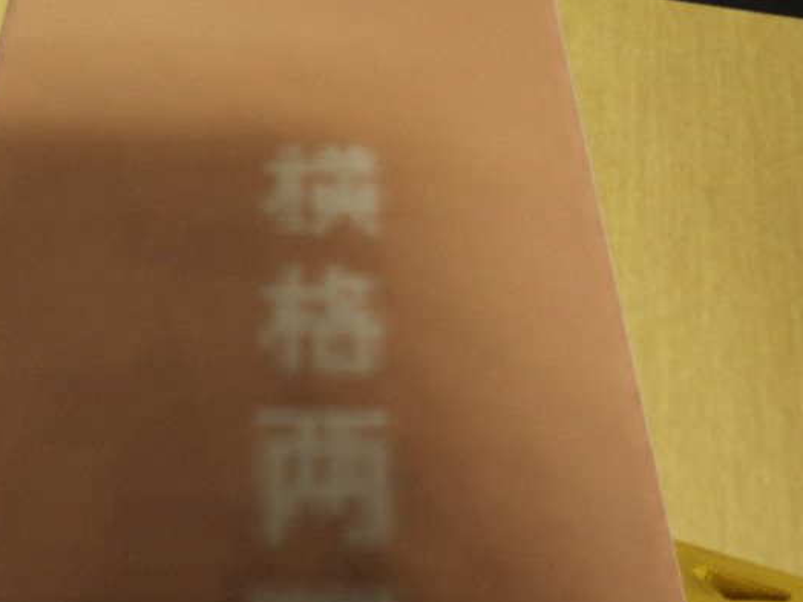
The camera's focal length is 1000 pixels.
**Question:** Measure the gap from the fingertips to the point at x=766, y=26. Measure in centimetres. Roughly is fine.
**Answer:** 29 cm

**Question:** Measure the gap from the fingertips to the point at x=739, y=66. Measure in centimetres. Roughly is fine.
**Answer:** 27 cm

